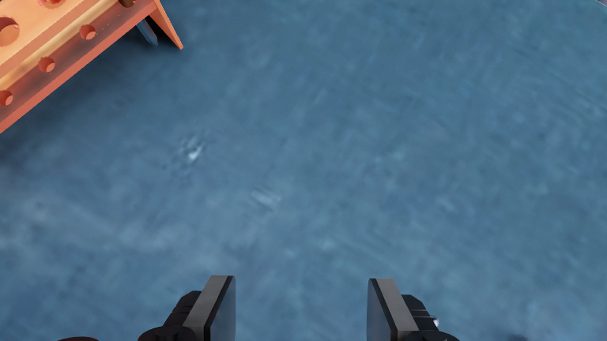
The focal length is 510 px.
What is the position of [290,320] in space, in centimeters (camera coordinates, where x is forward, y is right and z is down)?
(29.4, -0.8, 8.7)

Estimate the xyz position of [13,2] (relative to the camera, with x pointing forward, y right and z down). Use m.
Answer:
(0.211, -0.121, -0.070)

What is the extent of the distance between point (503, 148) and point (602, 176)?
64 mm

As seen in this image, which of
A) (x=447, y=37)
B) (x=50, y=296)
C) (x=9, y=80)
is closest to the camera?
(x=9, y=80)

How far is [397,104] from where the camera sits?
12.38 inches

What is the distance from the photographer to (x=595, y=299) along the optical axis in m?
0.302

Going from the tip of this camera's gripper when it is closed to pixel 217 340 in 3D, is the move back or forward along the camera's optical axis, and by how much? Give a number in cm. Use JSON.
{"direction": "back", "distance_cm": 2.3}

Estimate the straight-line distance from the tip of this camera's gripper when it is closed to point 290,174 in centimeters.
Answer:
16.2

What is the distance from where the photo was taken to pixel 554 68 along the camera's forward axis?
0.322 m

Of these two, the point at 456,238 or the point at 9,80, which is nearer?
the point at 9,80

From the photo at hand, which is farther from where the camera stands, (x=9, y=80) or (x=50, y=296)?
(x=50, y=296)

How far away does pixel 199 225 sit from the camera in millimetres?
300

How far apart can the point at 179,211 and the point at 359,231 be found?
0.354ft

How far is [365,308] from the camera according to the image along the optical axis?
0.296m

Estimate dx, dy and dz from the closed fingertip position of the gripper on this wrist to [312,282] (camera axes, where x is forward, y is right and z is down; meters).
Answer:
(0.149, 0.006, 0.023)

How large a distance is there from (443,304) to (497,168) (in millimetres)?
89

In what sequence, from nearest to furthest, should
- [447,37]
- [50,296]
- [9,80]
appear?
1. [9,80]
2. [50,296]
3. [447,37]

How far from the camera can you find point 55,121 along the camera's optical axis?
0.306m

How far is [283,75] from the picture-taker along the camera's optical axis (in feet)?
1.032

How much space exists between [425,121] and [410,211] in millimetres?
57

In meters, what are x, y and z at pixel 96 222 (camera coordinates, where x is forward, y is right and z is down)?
(0.298, -0.122, 0.030)

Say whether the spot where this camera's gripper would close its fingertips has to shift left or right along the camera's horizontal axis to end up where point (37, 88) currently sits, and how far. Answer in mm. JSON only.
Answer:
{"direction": "left", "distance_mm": 127}

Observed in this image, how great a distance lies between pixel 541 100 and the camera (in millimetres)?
318

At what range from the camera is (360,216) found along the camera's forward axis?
304 millimetres

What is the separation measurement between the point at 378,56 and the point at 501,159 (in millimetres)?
99

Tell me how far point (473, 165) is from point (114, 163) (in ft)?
0.713
